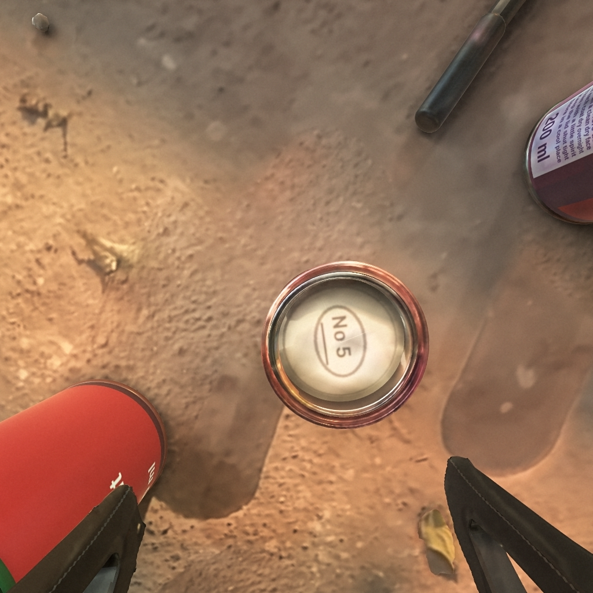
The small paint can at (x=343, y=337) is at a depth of 6.3 inches.
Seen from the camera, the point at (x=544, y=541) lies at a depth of 2.4 inches.
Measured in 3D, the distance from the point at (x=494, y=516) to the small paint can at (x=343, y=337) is 3.7 inches.
